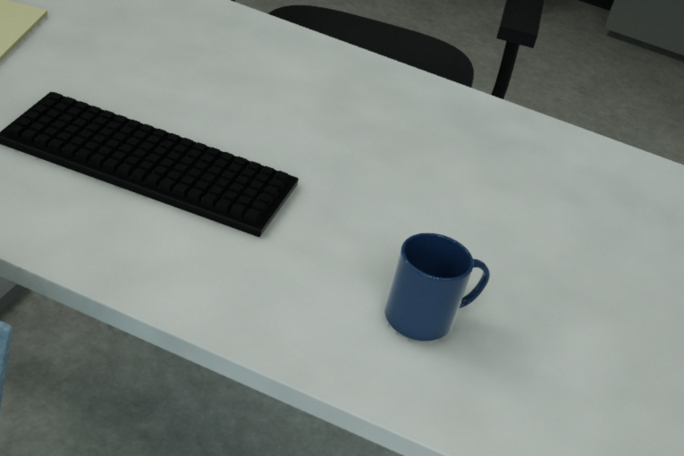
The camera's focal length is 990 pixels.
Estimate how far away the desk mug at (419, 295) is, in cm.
110.0
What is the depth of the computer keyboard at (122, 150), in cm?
128.2
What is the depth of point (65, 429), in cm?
185.2
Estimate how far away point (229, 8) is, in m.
1.618
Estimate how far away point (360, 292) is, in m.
1.150
